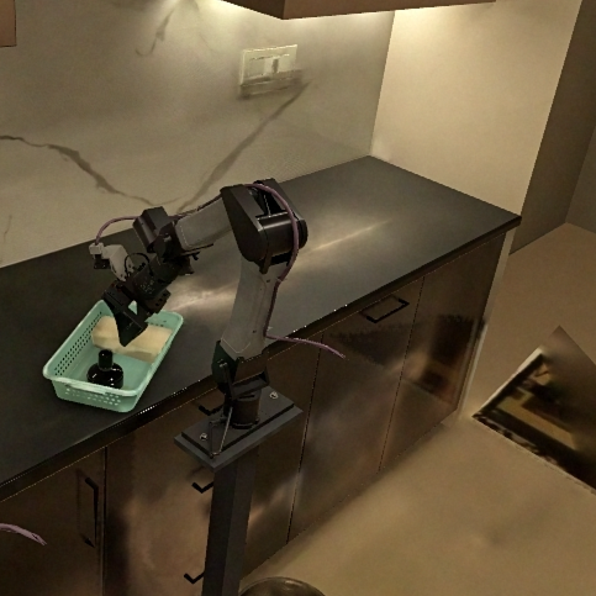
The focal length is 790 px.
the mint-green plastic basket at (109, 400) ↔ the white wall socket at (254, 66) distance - 1.08 m.
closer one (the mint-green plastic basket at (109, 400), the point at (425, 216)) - The mint-green plastic basket at (109, 400).
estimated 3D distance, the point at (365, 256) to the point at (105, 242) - 0.65 m.
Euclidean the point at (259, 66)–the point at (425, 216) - 0.64 m.
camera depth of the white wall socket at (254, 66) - 2.08 m.
